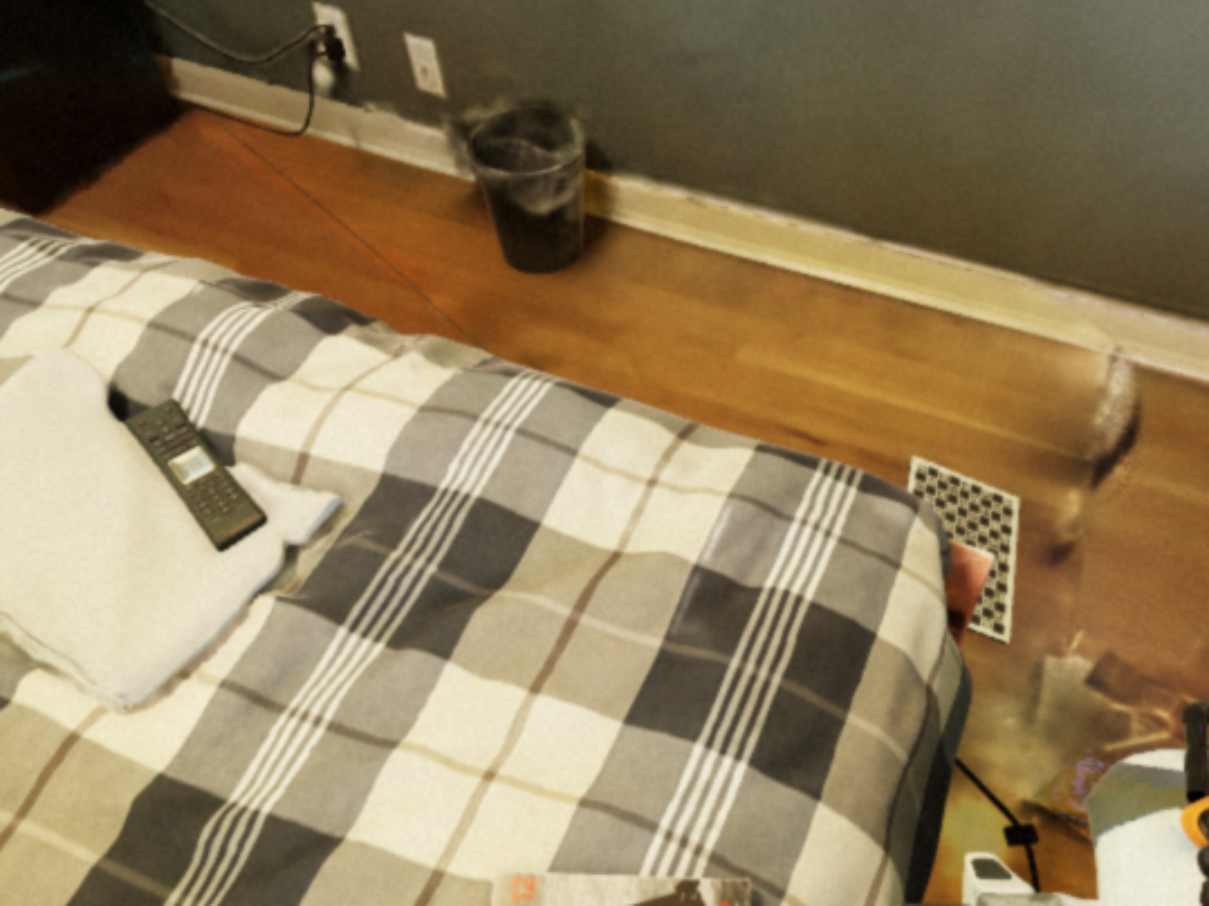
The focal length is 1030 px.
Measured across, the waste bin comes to one hundred ninety-four millimetres.
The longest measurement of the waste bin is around three hundred twelve millimetres.
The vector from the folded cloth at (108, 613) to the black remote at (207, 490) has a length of one hundred forty-eight millimetres.
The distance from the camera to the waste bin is one thousand nine hundred sixty-nine millimetres.
